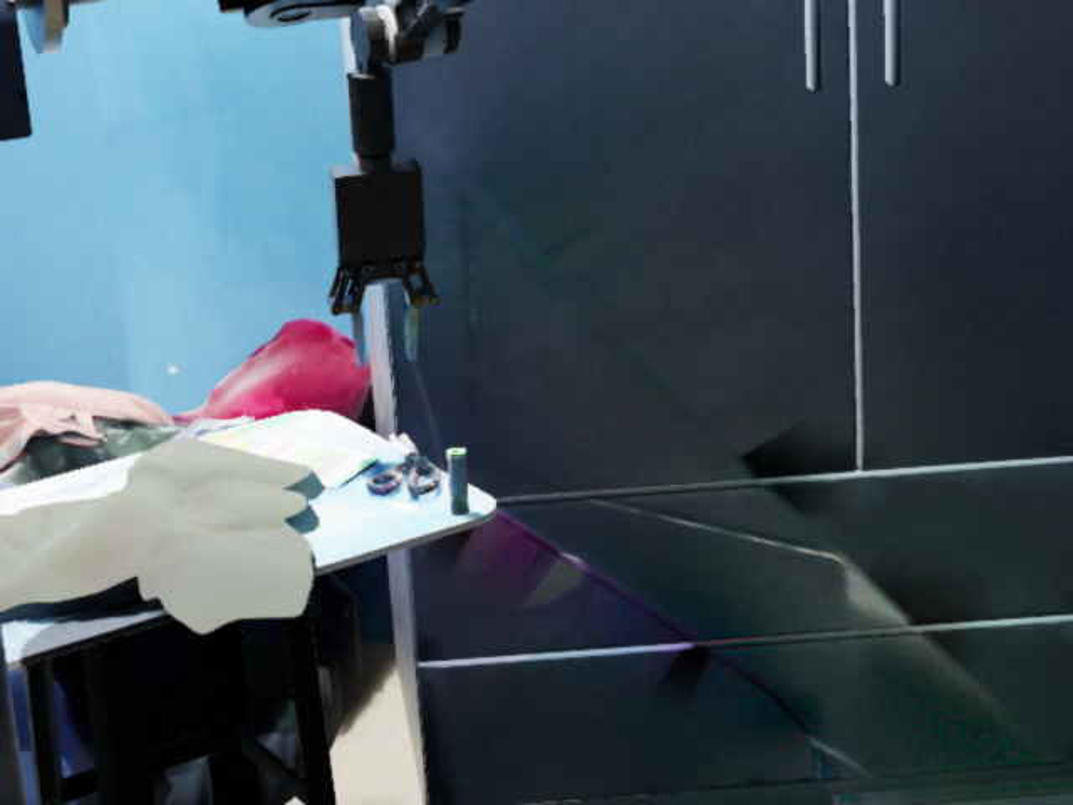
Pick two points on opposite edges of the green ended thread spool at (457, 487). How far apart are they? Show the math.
Actual size ≈ 7.3 cm
Edge pixels: (455, 447), (460, 516)
Apparent size = √((460 - 455)² + (516 - 447)²) = 69 px
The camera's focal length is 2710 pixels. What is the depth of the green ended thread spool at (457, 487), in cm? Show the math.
Depth = focal length × actual size / apparent size = 2710 × 7.3 / 69 = 286.7 cm
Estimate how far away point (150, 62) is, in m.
3.621
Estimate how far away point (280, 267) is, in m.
3.651
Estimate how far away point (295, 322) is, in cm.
367.3
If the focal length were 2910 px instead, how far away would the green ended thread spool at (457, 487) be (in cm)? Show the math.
Depth = focal length × actual size / apparent size = 2910 × 7.3 / 69 = 307.9 cm
